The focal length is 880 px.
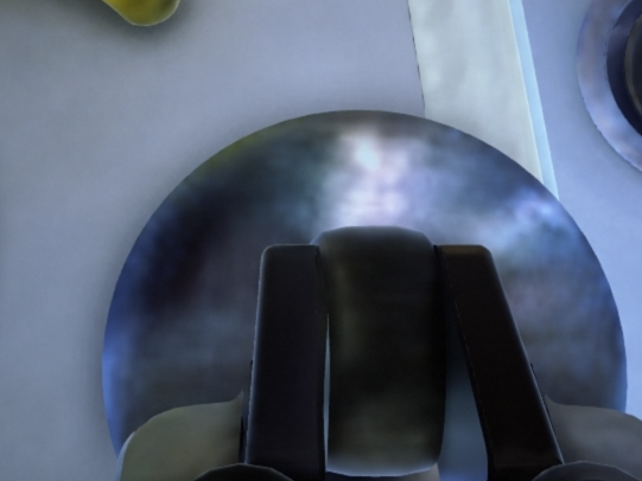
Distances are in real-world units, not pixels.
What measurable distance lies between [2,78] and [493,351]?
125 millimetres

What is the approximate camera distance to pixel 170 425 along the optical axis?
8.3 cm

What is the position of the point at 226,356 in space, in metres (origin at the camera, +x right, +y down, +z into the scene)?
(-0.014, 0.017, 0.129)

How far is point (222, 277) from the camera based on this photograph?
0.13m

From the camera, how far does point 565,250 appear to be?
137 millimetres

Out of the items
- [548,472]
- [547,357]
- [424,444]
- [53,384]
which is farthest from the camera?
[53,384]

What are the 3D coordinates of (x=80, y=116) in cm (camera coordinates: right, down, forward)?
(-4.7, -2.4, 17.3)

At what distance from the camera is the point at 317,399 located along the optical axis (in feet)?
0.27

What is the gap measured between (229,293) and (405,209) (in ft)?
0.10

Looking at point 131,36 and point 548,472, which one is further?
point 131,36

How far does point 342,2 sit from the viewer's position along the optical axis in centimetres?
17.9

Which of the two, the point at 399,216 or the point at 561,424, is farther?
the point at 399,216

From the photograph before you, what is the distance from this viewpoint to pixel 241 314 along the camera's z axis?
0.428 ft

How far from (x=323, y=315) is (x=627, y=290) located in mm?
285

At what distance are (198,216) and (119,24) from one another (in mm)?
60

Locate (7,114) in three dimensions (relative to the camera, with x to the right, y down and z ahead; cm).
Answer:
(-6.2, -2.5, 17.3)

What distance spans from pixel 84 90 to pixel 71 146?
12 millimetres

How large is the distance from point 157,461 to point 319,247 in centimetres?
3.8

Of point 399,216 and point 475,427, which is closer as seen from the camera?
point 475,427

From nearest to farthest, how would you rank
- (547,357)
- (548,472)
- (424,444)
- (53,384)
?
(548,472), (424,444), (547,357), (53,384)

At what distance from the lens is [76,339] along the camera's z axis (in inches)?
6.46

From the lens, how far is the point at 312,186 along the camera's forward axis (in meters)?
0.14

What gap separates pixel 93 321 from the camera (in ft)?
0.54
